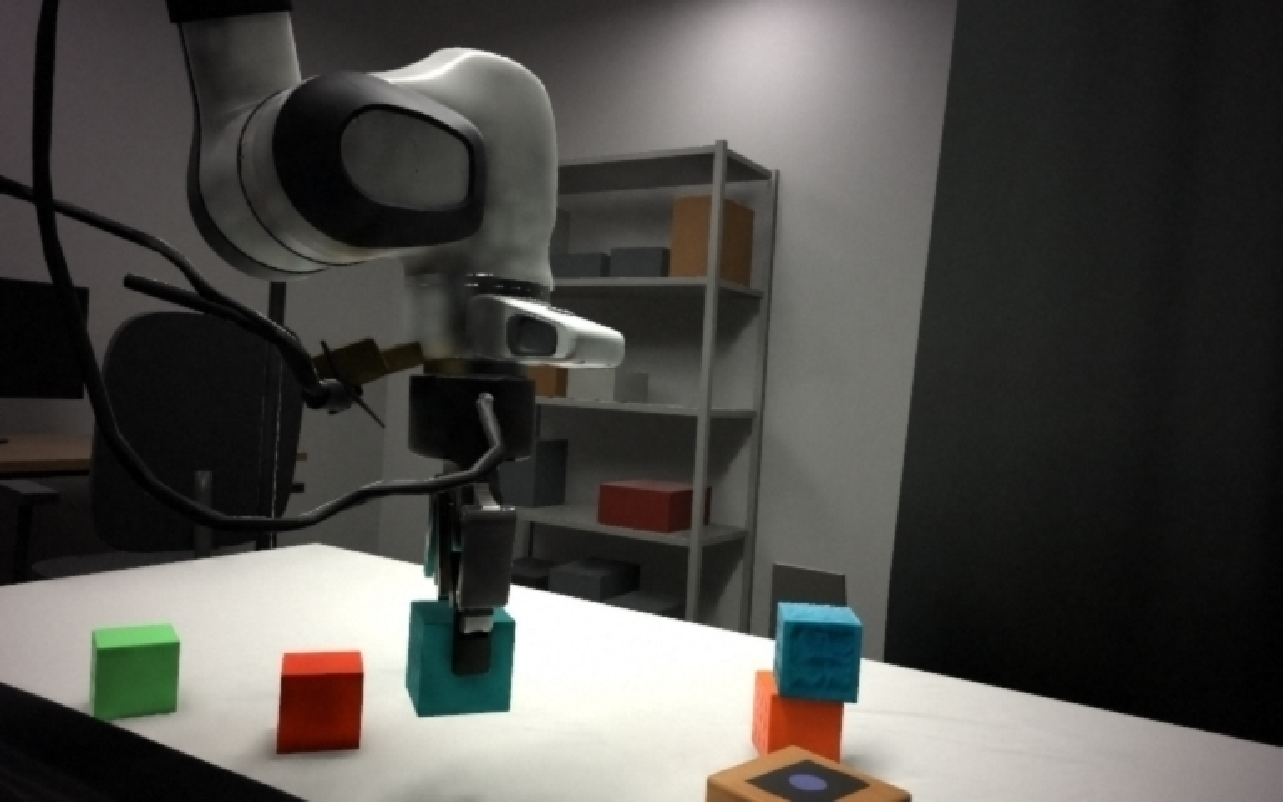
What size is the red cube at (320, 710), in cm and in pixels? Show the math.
Real size ~ 7.0 cm
Edge pixels: (318, 751), (323, 651)
Size in pixels = sqrt((323 - 318)**2 + (751 - 651)**2) = 100 px
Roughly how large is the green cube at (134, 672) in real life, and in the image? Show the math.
Real size ~ 6.9 cm
Edge pixels: (131, 626), (138, 716)
Size in pixels = sqrt((138 - 131)**2 + (716 - 626)**2) = 90 px
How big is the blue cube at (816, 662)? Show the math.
Real size ~ 6.9 cm
Edge pixels: (814, 699), (821, 604)
Size in pixels = sqrt((821 - 814)**2 + (699 - 604)**2) = 95 px
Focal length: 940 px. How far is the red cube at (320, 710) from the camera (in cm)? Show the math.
Distance from the camera = focal length * real size / size in pixels = 940 * 7.0 / 100 = 65.8 cm
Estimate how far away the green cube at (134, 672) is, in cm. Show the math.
Distance from the camera = focal length * real size / size in pixels = 940 * 6.9 / 90 = 72.1 cm
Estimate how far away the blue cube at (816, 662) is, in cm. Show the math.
Distance from the camera = focal length * real size / size in pixels = 940 * 6.9 / 95 = 68.3 cm
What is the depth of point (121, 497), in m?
2.072
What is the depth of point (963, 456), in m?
1.236
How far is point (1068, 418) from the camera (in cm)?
116.1
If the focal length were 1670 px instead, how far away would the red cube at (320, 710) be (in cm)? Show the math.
Distance from the camera = focal length * real size / size in pixels = 1670 * 7.0 / 100 = 116.9 cm
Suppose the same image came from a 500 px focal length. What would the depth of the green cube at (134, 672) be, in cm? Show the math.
Distance from the camera = focal length * real size / size in pixels = 500 * 6.9 / 90 = 38.3 cm
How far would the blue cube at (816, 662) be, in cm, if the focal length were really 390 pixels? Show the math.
Distance from the camera = focal length * real size / size in pixels = 390 * 6.9 / 95 = 28.3 cm
